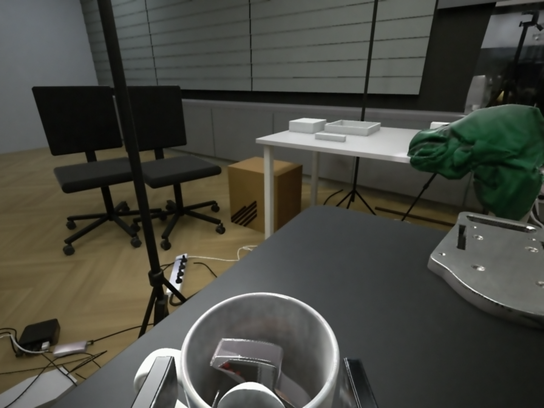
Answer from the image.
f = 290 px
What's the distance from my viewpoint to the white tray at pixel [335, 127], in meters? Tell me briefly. 1.683 m or so.
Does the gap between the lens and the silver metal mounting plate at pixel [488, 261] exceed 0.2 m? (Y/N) Y
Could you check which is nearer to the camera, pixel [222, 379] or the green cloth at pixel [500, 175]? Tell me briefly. Closer: pixel [222, 379]
